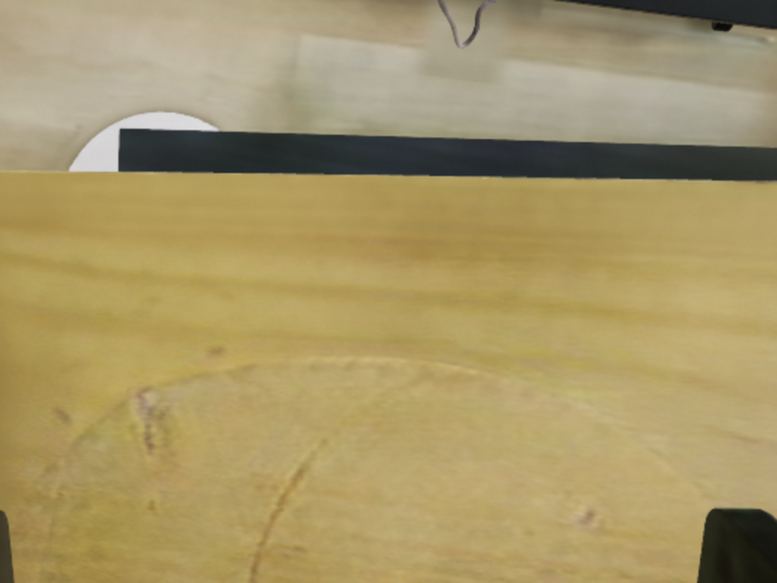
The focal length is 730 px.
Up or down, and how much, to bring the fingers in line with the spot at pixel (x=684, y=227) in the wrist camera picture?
Up: 1.0 centimetres

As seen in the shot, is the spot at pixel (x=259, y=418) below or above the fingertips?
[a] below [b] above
b

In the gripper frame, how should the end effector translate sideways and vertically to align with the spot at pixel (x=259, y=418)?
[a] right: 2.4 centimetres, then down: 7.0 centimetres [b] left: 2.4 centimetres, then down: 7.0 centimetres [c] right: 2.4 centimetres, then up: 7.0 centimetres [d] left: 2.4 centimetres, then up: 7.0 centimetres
b

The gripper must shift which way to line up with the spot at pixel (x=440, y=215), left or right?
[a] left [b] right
b

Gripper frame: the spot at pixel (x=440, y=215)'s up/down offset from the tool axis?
Up: 1.1 centimetres

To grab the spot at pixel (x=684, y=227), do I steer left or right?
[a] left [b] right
b

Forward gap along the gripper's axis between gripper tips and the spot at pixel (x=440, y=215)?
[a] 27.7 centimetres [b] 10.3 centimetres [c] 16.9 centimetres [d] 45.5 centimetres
c

